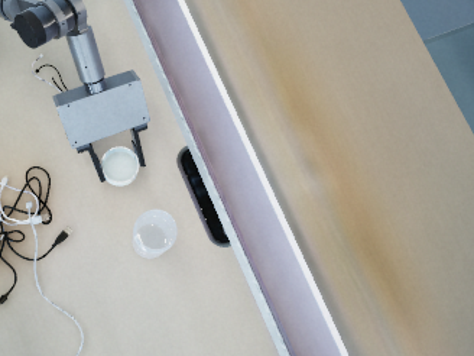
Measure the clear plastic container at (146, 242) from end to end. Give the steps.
Real size ≈ 7.7 cm
Opposite edges: (133, 243), (174, 222)
Size in pixels = √((174 − 133)² + (243 − 222)²) = 46 px
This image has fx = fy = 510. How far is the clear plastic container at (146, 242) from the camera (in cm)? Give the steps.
Depth = focal length × real size ÷ size in pixels = 510 × 7.7 ÷ 46 = 85.4 cm
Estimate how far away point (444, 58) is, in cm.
147.7
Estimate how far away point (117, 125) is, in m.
0.864
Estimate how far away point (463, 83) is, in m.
1.464
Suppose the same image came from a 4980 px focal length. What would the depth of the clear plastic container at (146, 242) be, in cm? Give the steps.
Depth = focal length × real size ÷ size in pixels = 4980 × 7.7 ÷ 46 = 833.6 cm
